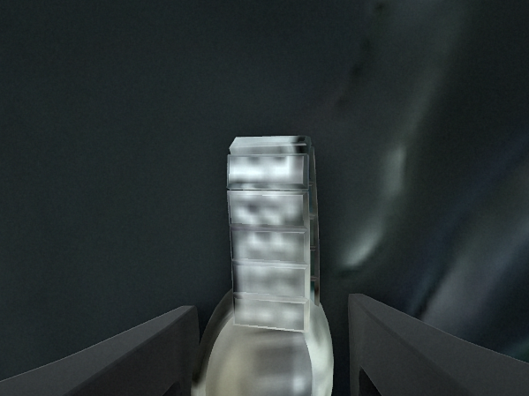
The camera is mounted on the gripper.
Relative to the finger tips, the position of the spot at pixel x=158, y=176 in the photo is higher.
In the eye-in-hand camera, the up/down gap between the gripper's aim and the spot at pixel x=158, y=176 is 0.028 m up.
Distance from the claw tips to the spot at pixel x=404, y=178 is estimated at 0.039 m.
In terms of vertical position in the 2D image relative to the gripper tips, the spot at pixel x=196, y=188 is further up.
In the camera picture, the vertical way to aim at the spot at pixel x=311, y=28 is up.
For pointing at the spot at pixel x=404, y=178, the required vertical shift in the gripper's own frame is up.
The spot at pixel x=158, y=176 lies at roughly 0.082 m from the camera.
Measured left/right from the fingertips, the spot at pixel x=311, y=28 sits 0.008 m right.
